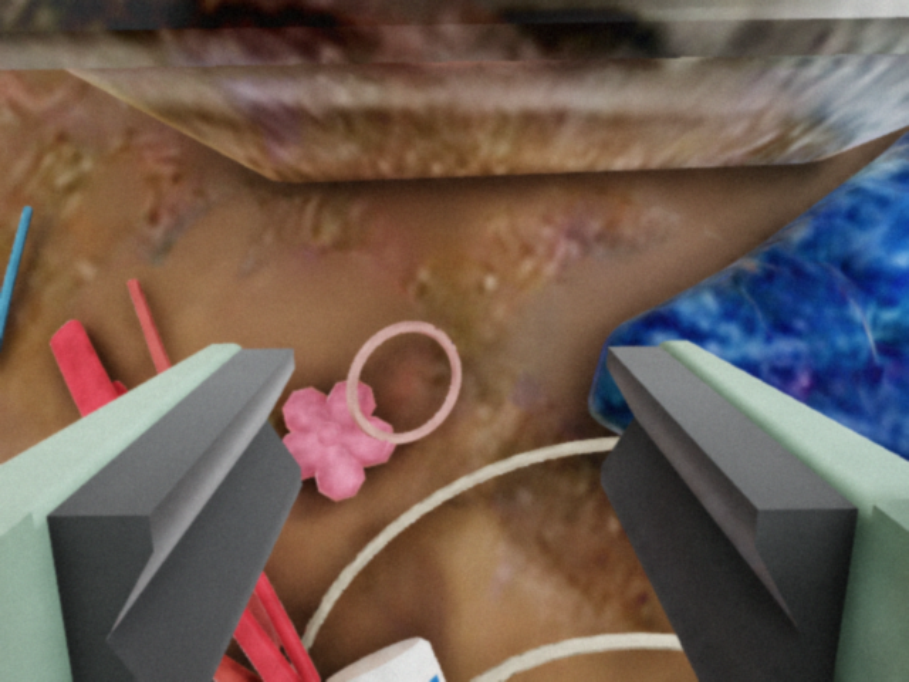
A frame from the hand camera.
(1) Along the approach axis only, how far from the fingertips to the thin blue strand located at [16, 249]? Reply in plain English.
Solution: For the fingertips to be even with the thin blue strand located at [16, 249], the arm must advance 78 mm.
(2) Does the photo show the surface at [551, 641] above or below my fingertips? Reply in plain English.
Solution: In the photo, the surface at [551, 641] is below the fingertips.
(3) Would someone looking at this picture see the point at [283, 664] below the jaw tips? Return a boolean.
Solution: True.
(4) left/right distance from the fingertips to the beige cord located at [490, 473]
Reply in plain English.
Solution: The side offset from the fingertips to the beige cord located at [490, 473] works out to 9 mm right.
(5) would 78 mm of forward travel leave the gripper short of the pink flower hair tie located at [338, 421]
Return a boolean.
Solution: false
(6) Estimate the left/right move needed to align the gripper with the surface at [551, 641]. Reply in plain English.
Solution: The lateral shift required before the jaws line up with the surface at [551, 641] is 23 mm right.
